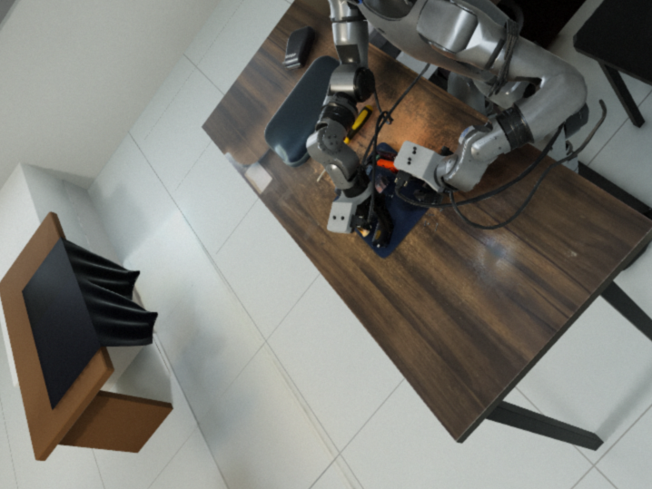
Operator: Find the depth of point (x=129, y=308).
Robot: 2.64 metres
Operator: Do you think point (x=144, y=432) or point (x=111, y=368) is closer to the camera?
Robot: Point (x=111, y=368)
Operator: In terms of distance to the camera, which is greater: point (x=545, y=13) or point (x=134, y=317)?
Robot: Point (x=134, y=317)
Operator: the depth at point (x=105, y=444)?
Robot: 2.59 metres
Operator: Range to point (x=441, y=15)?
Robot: 0.93 metres
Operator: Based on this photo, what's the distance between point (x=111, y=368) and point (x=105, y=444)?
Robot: 0.50 metres
